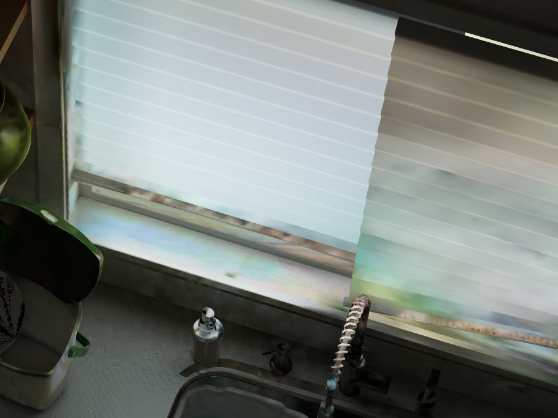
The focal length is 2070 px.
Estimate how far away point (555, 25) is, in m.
3.525
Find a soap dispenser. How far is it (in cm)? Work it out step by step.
Location: (205, 345)
Edges: (192, 337), (223, 337)
Apparent span = 223 - 192 = 31 px
True span ~ 6.6 cm
Distance = focal length * true span / apparent span = 2070 * 6.6 / 31 = 440.7 cm
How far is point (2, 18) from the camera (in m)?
3.866
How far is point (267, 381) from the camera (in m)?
4.478
